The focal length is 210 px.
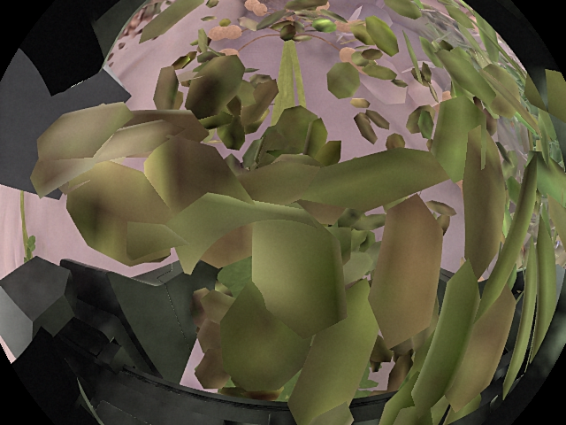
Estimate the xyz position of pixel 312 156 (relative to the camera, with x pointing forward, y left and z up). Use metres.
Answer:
(0.063, -0.009, 0.017)

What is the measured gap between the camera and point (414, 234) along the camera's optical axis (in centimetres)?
2.1

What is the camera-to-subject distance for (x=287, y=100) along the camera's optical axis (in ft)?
0.401

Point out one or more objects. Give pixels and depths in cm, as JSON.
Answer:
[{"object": "peanut", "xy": [213, 35], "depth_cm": 14.0}]

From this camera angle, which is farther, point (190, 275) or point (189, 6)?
point (190, 275)

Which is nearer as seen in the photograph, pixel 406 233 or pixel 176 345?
pixel 406 233

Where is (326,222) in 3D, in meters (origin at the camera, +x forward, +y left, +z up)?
(0.032, -0.007, -0.002)

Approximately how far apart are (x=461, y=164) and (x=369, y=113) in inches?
2.38

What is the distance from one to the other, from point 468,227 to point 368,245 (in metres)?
0.079

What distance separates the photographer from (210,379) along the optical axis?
0.149 ft

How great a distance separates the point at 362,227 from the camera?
0.078 m

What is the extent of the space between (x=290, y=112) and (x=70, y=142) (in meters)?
0.074

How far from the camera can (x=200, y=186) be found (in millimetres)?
19

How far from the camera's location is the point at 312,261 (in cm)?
1.9

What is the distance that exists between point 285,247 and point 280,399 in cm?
12.3

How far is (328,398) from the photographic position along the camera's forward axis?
19 millimetres

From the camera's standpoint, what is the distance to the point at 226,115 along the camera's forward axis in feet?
0.205

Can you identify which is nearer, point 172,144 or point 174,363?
point 172,144
